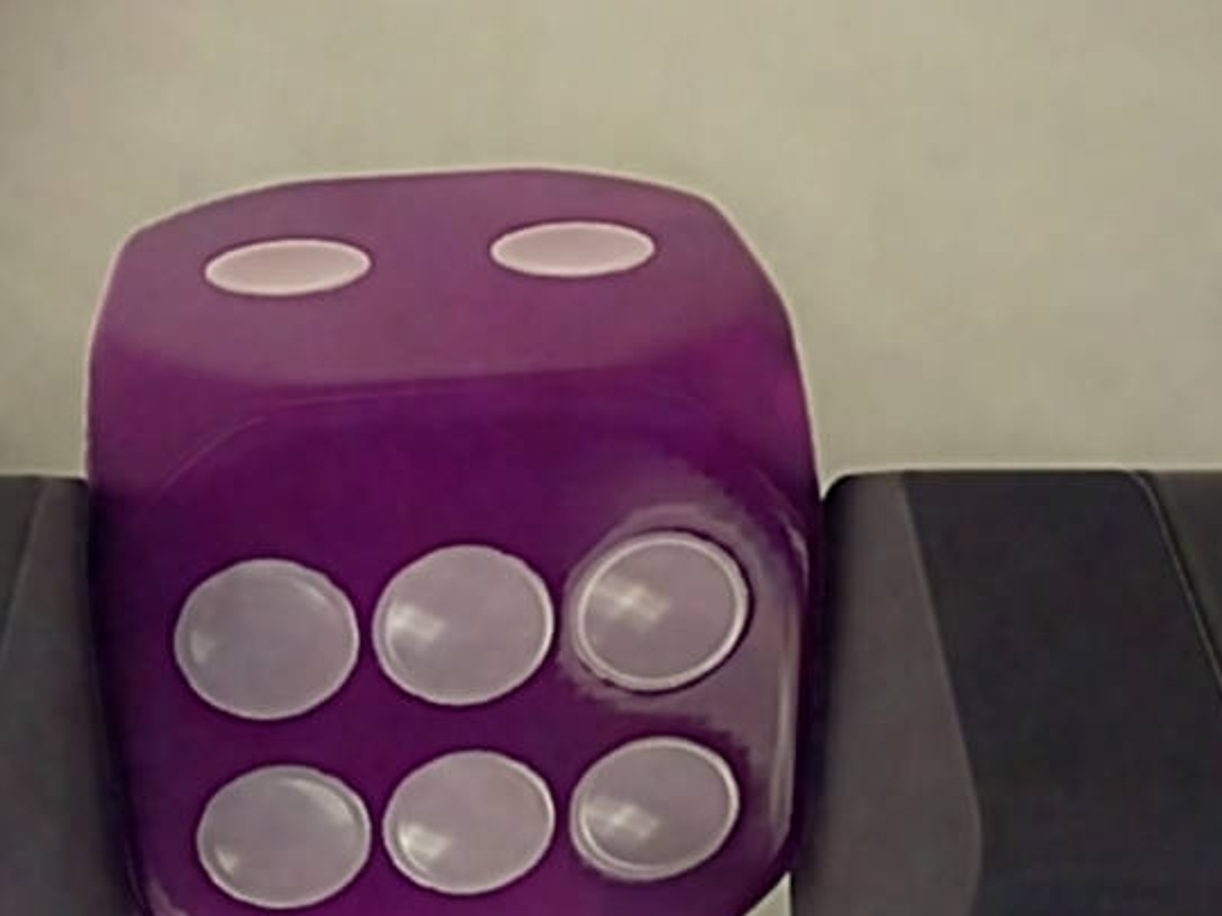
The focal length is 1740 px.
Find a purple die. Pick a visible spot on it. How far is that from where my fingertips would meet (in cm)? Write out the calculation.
Where the fingertips would meet: pixel (472, 572), depth ≈ 9.6 cm
Purple die: pixel (443, 724), depth ≈ 8.6 cm
Forward = object depth - fingertip depth = 8.6 - 9.6 = -1.0 cm
Right of the fingertips ≈ -0.1 cm
Down from the fingertips ≈ 0.7 cm
Total distance = √(forward² + right² + down²) = √((-1.0)² + (-0.1)² + 0.7²) = 1.2 cm
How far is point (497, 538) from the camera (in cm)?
8.2
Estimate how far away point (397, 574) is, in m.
0.082
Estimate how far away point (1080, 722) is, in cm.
6.3
